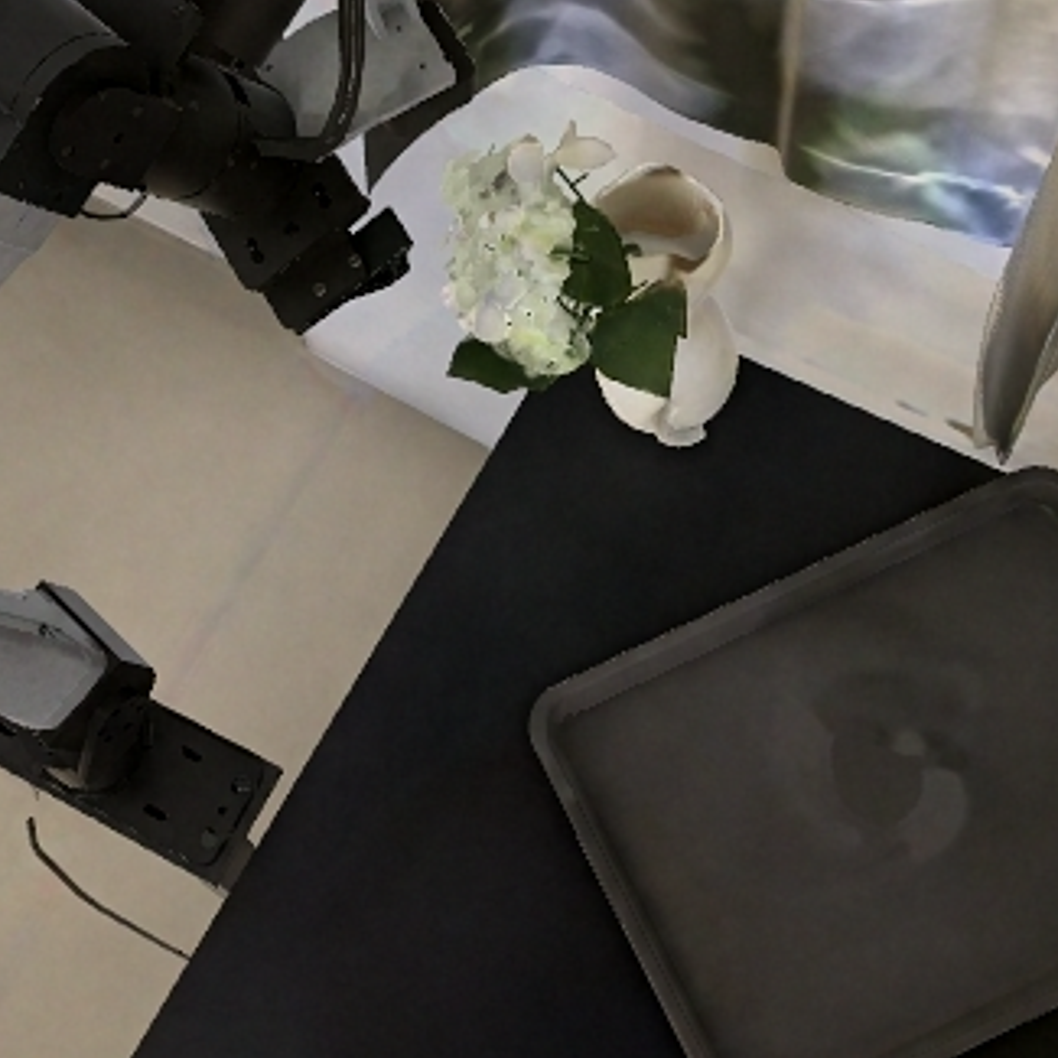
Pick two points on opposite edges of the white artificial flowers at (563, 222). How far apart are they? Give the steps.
Real span ~ 12.1 cm
Opposite edges: (563, 130), (563, 374)
Span in the image = 374 - 130 = 244 px
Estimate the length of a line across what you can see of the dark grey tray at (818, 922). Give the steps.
Real span ~ 28.0 cm
Opposite edges: (813, 566), (1031, 1018)
Span in the image = sqrt((1031 - 813)**2 + (1018 - 566)**2) = 502 px
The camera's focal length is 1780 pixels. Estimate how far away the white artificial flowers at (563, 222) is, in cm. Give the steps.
Depth = focal length * real span / span in the image = 1780 * 12.1 / 244 = 88.3 cm
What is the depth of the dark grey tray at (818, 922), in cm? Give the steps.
Depth = focal length * real span / span in the image = 1780 * 28.0 / 502 = 99.3 cm
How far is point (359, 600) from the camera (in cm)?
188.4
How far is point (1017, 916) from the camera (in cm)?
100.0
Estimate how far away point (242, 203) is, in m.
0.73
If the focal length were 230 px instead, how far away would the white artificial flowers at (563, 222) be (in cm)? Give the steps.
Depth = focal length * real span / span in the image = 230 * 12.1 / 244 = 11.4 cm
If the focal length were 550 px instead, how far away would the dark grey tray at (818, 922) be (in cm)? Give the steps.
Depth = focal length * real span / span in the image = 550 * 28.0 / 502 = 30.7 cm
